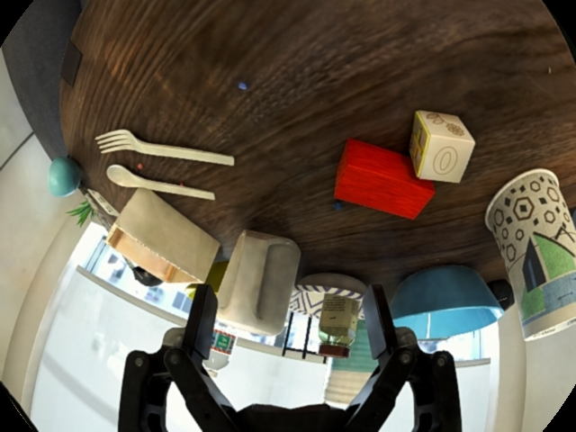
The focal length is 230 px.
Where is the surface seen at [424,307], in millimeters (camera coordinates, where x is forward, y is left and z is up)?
(193, -139, -93)

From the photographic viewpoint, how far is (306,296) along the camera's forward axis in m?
0.364

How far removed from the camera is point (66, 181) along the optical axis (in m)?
0.209

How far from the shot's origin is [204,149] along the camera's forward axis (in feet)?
0.578

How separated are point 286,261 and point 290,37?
201 millimetres

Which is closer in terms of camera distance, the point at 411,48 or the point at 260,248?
the point at 411,48

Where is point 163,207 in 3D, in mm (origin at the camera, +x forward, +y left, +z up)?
(248, 149, 10)

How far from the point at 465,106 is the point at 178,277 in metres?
0.391

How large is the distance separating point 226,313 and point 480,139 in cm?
24.8

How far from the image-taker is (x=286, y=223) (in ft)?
0.766

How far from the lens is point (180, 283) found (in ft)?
1.009

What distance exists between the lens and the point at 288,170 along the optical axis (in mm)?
176

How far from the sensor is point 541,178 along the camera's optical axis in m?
0.097

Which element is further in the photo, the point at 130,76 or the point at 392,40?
the point at 130,76

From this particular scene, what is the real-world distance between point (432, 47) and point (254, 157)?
14.4 centimetres

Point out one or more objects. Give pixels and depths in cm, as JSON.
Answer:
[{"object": "wooden box", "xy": [136, 229], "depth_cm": 21.5}, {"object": "beige pitcher", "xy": [247, 281], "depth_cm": 19.3}, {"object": "small wooden cube", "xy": [436, 147], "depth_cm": 9.7}, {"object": "red block", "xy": [400, 192], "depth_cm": 12.8}, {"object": "blue bowl", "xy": [440, 301], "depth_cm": 18.5}, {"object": "paper cup", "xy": [525, 224], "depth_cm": 10.2}]

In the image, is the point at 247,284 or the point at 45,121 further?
the point at 45,121

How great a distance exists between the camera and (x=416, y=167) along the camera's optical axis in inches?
4.70
